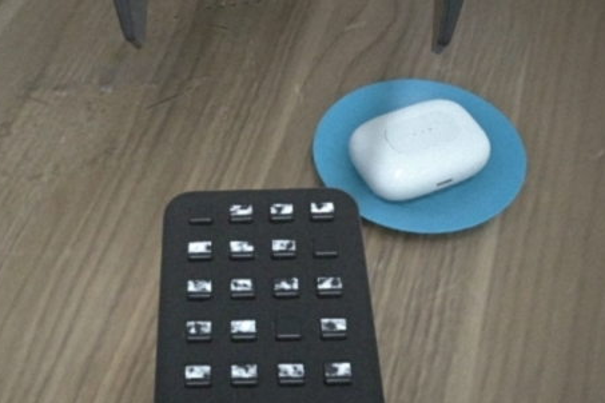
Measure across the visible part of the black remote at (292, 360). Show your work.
True size ≈ 5.1 cm
Opposite edges: (154, 360), (378, 360)
Size in the image = 378 - 154 = 224 px
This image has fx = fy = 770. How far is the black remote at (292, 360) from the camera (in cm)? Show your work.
Depth = focal length × true size / size in the image = 770 × 5.1 / 224 = 17.5 cm
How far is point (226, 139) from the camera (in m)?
0.38
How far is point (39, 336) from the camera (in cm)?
32.2
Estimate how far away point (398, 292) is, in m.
0.33
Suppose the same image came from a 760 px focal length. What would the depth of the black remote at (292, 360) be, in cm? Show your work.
Depth = focal length × true size / size in the image = 760 × 5.1 / 224 = 17.3 cm
